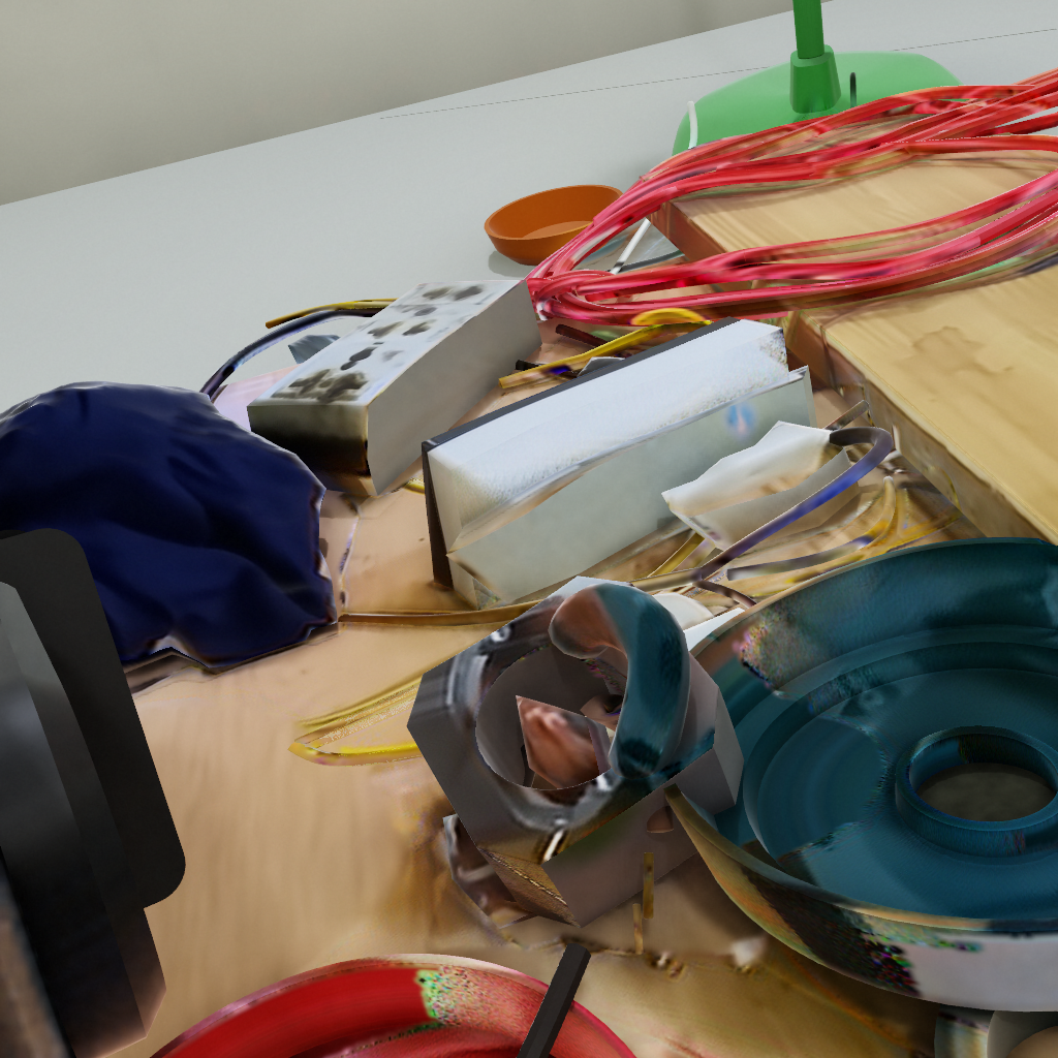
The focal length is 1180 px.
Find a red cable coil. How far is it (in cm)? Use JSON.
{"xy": [858, 242], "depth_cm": 40.7}
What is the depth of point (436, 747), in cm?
23.6
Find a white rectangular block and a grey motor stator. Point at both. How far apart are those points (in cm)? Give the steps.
White rectangular block: at (600, 445), depth ≈ 33.3 cm
Grey motor stator: at (519, 868), depth ≈ 21.9 cm
Difference across the image ≈ 8.9 cm
Depth difference = 33.3 − 21.9 = 11.4 cm
Total distance = √(difference across the image² + depth difference²) = √(8.9² + 11.4²) = 14.5 cm
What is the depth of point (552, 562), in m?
0.329
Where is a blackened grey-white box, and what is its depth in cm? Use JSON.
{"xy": [428, 353], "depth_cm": 40.9}
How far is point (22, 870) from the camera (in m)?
0.098
